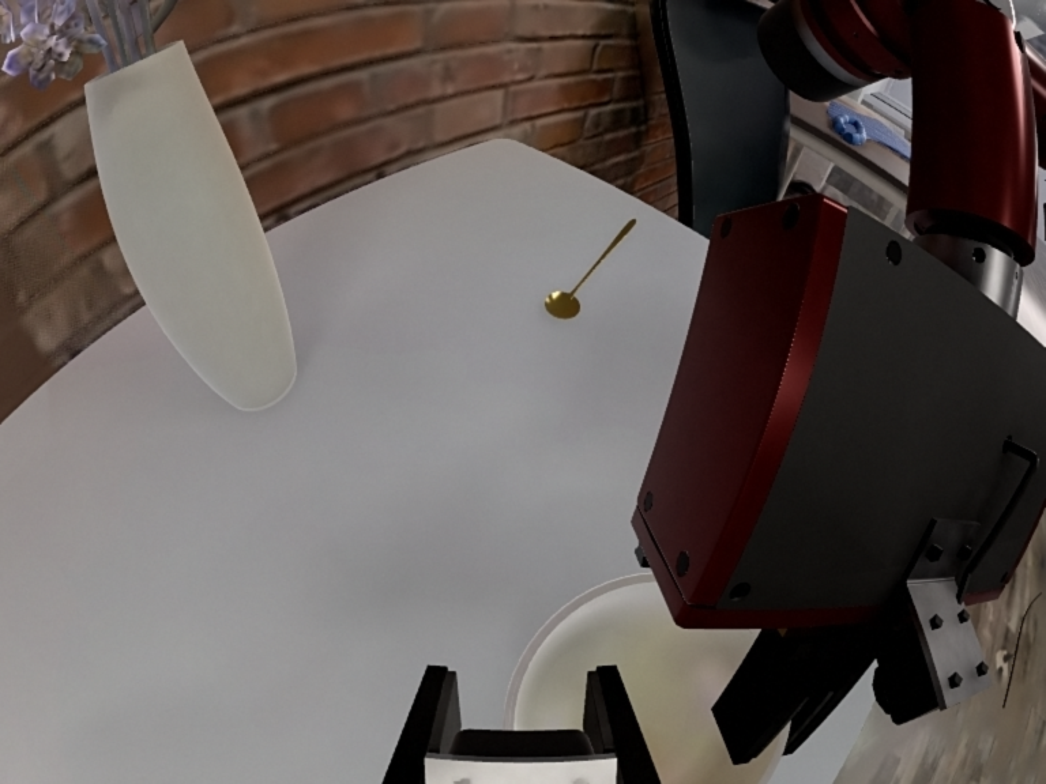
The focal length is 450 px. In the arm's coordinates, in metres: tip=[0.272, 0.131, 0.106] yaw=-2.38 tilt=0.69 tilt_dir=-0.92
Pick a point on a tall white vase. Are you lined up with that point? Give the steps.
Tall white vase: at (240, 342)
Spot straight below the gripper: (517, 698)
Gap right in the picture ~ -0.146 m
Gap up in the picture ~ 0.147 m
Picture right, in the arm's axes = (cos(yaw), sin(yaw)) = (cos(-2.38), sin(-2.38)) = (-0.724, -0.690)
Picture up, in the arm's axes = (-sin(yaw), cos(yaw)) = (0.690, -0.724)
Move = gap right * picture right + gap up * picture up = -0.146 * (-0.724, -0.690) + 0.147 * (0.690, -0.724) = (0.207, -0.006) m
Target = tip + move = (0.272, 0.131) + (0.207, -0.006) = (0.479, 0.125) m
Length of the move = sqrt(0.207**2 + (-0.006)**2) = 0.207 m
Lined up (within 0.02 m)? 0.207 >= 0.02, so no
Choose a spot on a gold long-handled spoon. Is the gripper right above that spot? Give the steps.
Gold long-handled spoon: at (557, 300)
Spot straight below the gripper: (517, 698)
Gap right in the picture ~ 0.032 m
Gap up in the picture ~ 0.258 m
Picture right, in the arm's axes = (cos(yaw), sin(yaw)) = (cos(-2.38), sin(-2.38)) = (-0.724, -0.690)
Picture up, in the arm's axes = (-sin(yaw), cos(yaw)) = (0.690, -0.724)
Move = gap right * picture right + gap up * picture up = 0.032 * (-0.724, -0.690) + 0.258 * (0.690, -0.724) = (0.155, -0.209) m
Target = tip + move = (0.272, 0.131) + (0.155, -0.209) = (0.427, -0.078) m
Length of the move = sqrt(0.155**2 + (-0.209)**2) = 0.260 m
Lined up (within 0.02 m)? 0.260 >= 0.02, so no
